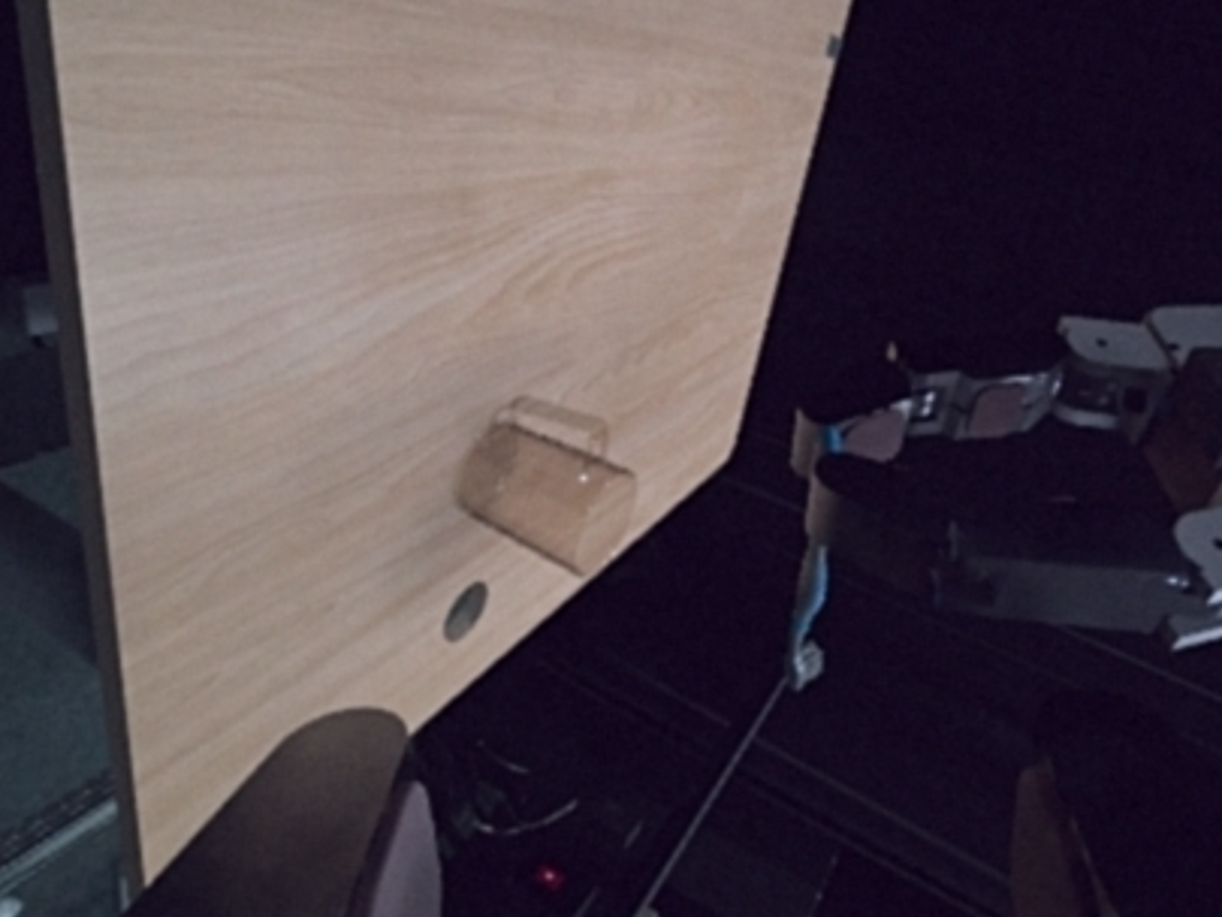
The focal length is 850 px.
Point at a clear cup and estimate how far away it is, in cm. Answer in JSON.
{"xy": [586, 508], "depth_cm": 52.5}
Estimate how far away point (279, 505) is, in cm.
42.8
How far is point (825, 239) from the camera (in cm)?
195.0
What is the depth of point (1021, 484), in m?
1.85
